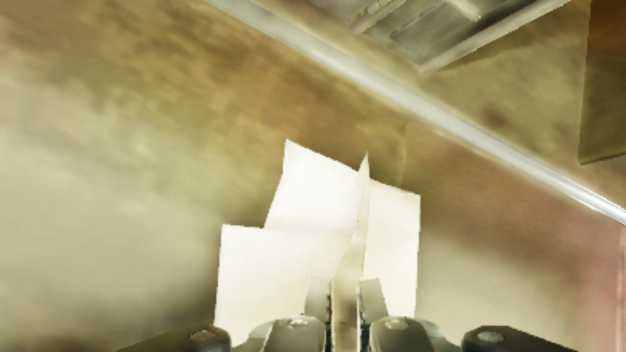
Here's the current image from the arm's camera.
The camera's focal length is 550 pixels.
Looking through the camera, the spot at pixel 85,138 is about 19.0 cm away.
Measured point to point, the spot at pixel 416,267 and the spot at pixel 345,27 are 11.1 cm apart.
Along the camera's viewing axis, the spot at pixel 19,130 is 18.1 cm out.
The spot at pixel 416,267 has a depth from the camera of 24.3 cm.
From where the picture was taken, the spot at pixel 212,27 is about 22.1 cm away.
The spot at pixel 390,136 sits 25.5 cm from the camera.
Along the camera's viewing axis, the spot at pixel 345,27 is 24.7 cm out.
